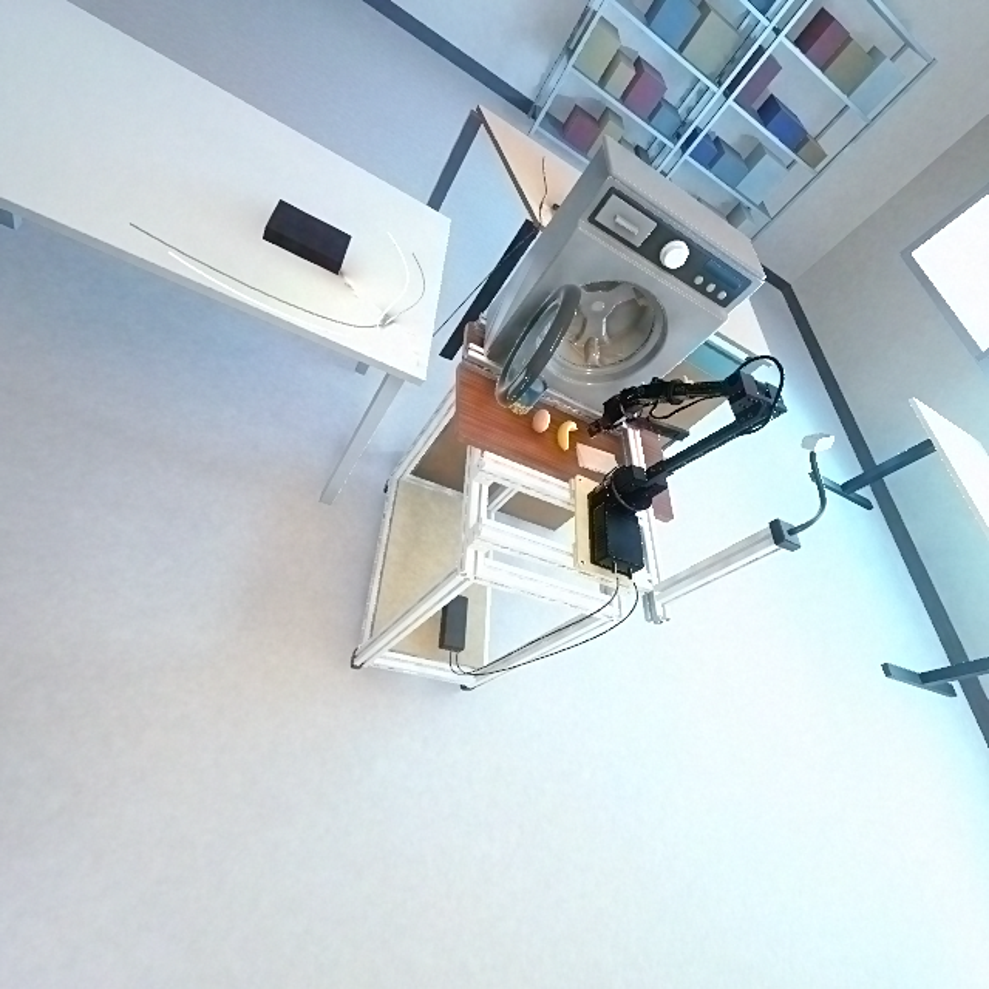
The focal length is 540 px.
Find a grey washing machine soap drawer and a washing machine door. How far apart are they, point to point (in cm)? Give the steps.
Grey washing machine soap drawer: at (637, 231), depth ≈ 95.9 cm
Washing machine door: at (518, 377), depth ≈ 92.7 cm
Offset in the image plane ≈ 34.1 cm
Depth offset = 95.9 - 92.7 = 3.2 cm
Straight-line distance = √(offset in the image plane² + depth offset²) = √(34.1² + 3.2²) = 34.2 cm
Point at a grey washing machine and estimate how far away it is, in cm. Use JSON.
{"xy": [700, 297], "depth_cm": 108.3}
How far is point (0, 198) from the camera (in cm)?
92.2
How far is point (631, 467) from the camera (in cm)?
101.8
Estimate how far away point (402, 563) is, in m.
1.589
